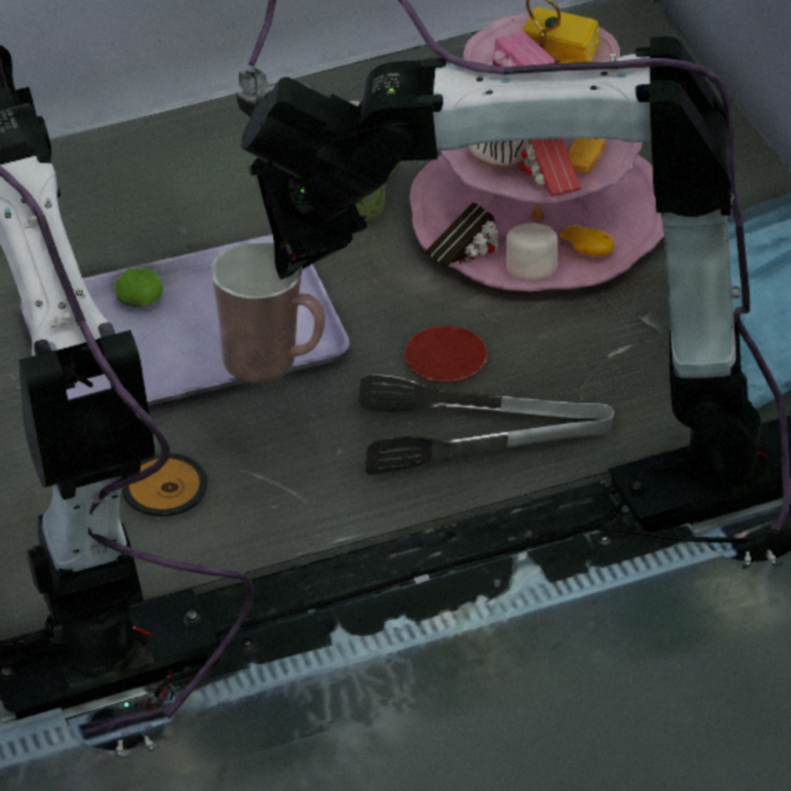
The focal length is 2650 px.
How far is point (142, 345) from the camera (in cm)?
271.0
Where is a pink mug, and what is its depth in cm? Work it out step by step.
Position in the image: (245, 274)
Edge pixels: (261, 241), (278, 378)
Size in pixels = √((278 - 261)² + (378 - 241)²) = 138 px
Real size ≈ 12.9 cm
Depth = focal length · real size / size in pixels = 2650 · 12.9 / 138 = 247.7 cm
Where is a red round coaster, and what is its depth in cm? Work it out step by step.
Position in the image: (450, 358)
Edge pixels: (404, 354), (486, 354)
Size in pixels = 486 - 404 = 82 px
Real size ≈ 8.2 cm
Depth = focal length · real size / size in pixels = 2650 · 8.2 / 82 = 265.0 cm
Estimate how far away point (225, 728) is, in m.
2.332
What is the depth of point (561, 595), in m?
2.408
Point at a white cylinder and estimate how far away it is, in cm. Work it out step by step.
Position in the image: (523, 242)
Edge pixels: (532, 222), (532, 279)
Size in pixels = 279 - 222 = 57 px
Real size ≈ 6.1 cm
Depth = focal length · real size / size in pixels = 2650 · 6.1 / 57 = 283.6 cm
